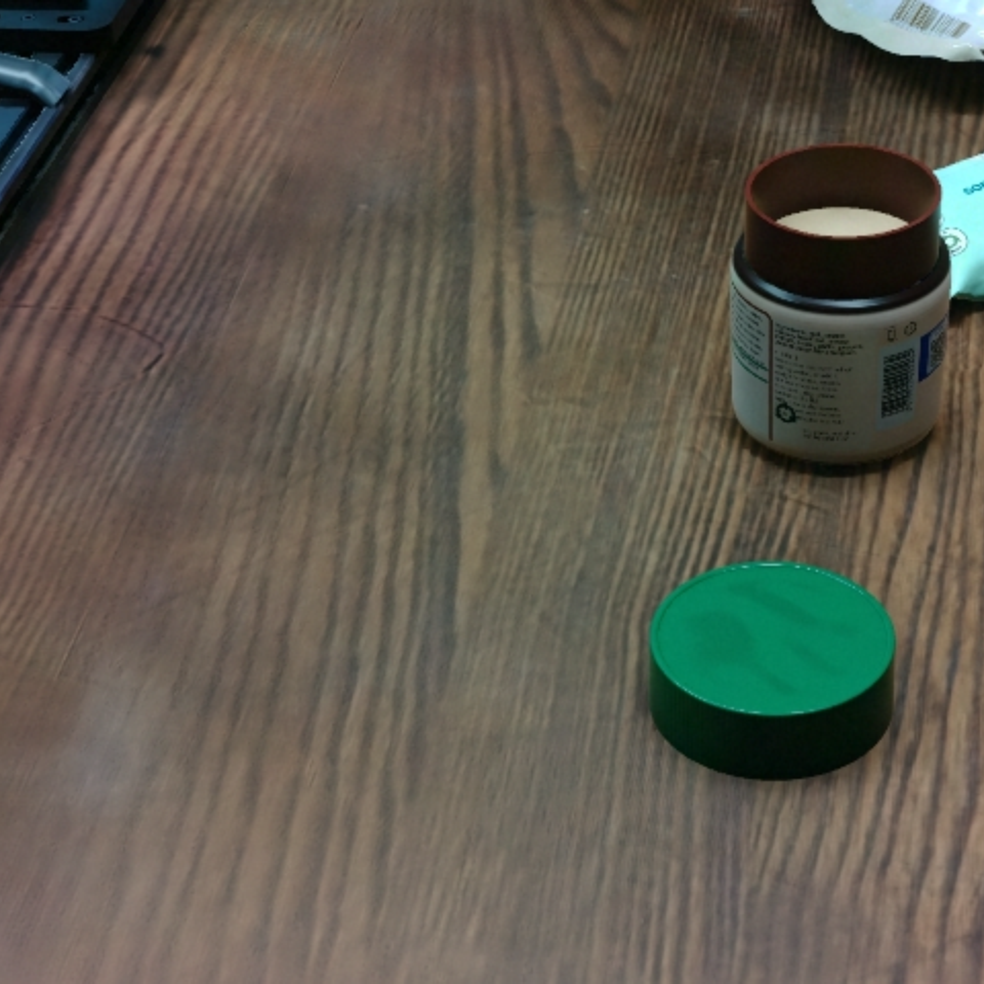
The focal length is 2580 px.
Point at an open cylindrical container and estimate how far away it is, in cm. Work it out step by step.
Position in the image: (837, 220)
Edge pixels: (840, 143), (840, 465)
Size in the image = 465 - 143 = 322 px
True size ≈ 10.1 cm
Distance = focal length × true size / size in the image = 2580 × 10.1 / 322 = 80.9 cm
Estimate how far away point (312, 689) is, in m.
0.732
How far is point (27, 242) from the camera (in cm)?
94.8
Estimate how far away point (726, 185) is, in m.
0.953
